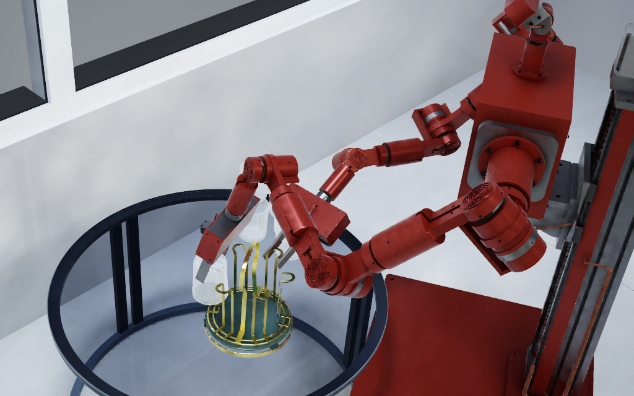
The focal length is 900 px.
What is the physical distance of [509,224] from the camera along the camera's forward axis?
1.44 metres

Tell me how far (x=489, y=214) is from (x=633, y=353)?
1.47m

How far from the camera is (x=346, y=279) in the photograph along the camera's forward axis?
1.60 m

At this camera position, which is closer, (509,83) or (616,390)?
(509,83)

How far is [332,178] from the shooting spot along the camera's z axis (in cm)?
203.5

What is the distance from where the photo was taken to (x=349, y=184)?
324.3cm

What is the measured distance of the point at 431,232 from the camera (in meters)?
1.49

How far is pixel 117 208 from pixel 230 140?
1.483 ft

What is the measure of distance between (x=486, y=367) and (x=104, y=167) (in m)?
1.17

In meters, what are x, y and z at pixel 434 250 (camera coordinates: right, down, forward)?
(0.391, 0.176, 2.980)

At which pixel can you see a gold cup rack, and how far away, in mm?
(243,317), 1950 mm

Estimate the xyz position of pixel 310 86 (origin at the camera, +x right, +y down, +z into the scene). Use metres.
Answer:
(-0.022, -0.381, 3.083)

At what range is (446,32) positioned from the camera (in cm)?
362.0

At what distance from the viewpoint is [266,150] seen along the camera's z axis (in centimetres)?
306.1

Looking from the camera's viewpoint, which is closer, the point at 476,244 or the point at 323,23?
the point at 476,244

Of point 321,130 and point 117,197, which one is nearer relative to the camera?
point 117,197

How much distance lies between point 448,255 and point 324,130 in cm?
67.3

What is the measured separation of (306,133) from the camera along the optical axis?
319.4cm
